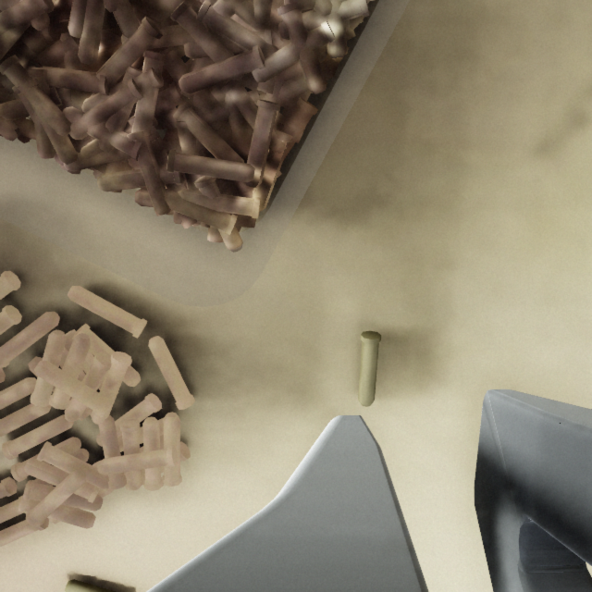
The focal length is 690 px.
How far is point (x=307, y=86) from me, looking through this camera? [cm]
approximately 6.9 cm

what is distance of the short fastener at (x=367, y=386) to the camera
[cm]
approximately 8.5 cm

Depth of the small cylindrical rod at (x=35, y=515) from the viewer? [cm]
approximately 8.7 cm

